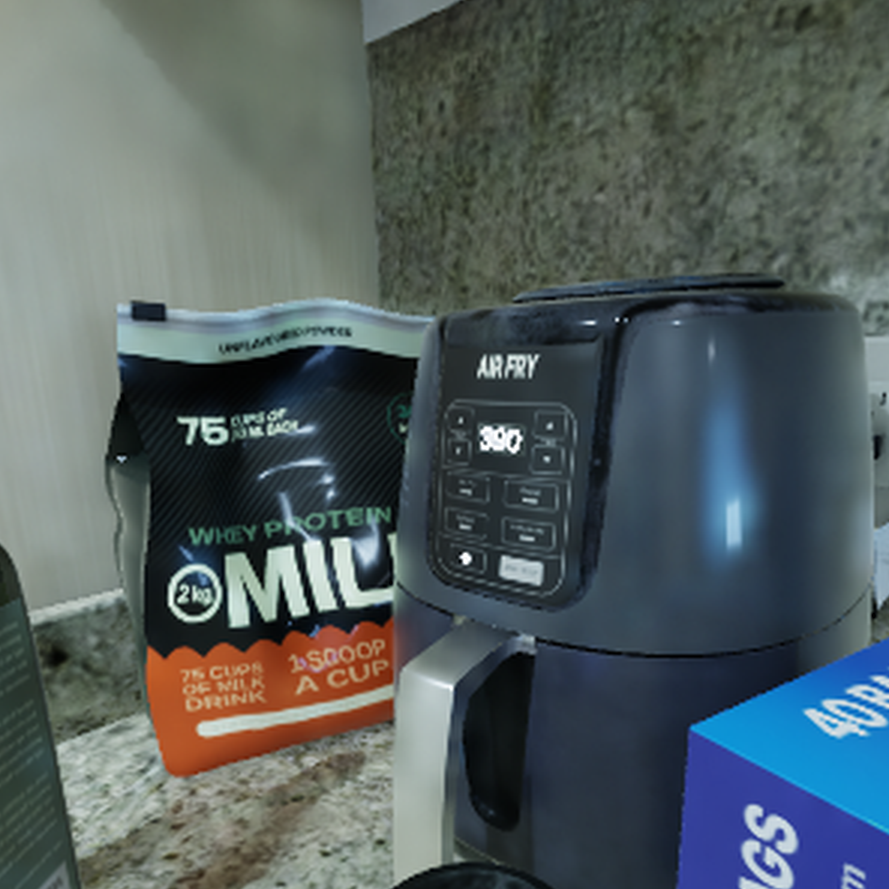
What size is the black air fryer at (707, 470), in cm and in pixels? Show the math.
True span: about 23.5 cm
Opposite edges: (405, 450), (873, 482)
Span in pixels = sqrt((873 - 405)^2 + (482 - 450)^2) = 469 px
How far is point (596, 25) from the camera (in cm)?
52.4
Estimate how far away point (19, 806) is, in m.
0.321
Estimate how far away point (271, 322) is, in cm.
51.1
